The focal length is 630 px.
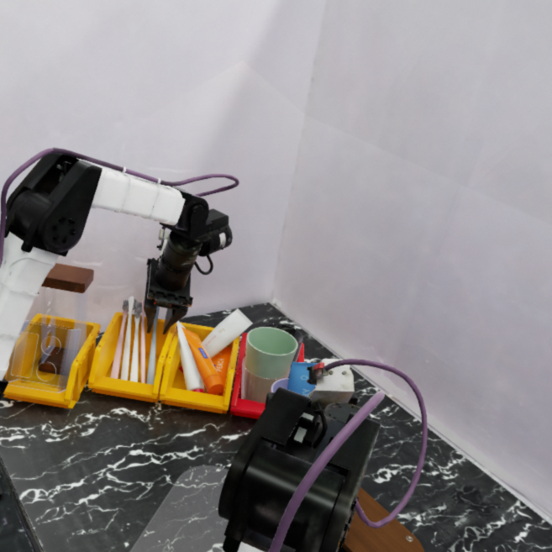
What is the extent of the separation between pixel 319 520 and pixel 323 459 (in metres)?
0.06

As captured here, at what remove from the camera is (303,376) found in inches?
35.27

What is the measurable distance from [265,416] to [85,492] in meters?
0.49

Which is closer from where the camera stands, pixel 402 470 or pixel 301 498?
pixel 301 498

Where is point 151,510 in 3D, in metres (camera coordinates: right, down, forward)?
(-0.175, 0.330, 0.859)

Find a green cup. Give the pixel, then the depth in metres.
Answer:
(264, 347), 1.105 metres

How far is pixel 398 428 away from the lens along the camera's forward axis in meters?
1.14

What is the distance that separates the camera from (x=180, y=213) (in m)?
0.98

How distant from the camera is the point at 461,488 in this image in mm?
1023

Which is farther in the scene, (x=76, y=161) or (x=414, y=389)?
(x=76, y=161)

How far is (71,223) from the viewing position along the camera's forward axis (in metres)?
0.82

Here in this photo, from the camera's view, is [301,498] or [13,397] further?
[13,397]

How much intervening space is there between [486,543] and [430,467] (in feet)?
0.53

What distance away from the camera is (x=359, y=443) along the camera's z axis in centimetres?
48.2

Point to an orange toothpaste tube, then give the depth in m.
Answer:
[206,370], 1.081 m

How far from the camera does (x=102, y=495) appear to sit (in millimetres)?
868

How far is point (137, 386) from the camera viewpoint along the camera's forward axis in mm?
1055

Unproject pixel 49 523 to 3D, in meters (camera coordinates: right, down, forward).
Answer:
(-0.301, 0.330, 0.805)

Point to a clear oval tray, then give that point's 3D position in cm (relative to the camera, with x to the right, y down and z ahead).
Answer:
[167, 550], at (-14.1, 35.9, 79.6)

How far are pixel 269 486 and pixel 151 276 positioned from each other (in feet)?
2.35
